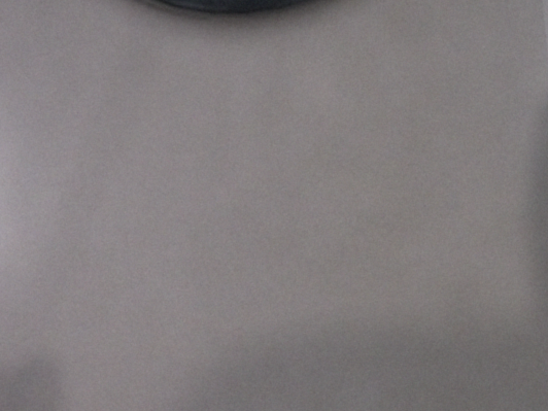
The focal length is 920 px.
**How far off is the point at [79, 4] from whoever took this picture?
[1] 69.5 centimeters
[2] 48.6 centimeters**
2

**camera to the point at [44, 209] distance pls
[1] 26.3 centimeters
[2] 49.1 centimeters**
2

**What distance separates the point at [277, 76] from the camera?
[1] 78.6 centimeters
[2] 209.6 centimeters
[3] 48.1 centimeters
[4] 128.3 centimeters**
3

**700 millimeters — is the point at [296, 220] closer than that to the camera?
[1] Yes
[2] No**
1

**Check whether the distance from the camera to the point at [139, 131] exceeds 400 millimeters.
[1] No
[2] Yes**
2

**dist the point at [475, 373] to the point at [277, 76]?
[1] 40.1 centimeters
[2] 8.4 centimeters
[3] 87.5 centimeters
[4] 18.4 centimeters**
4

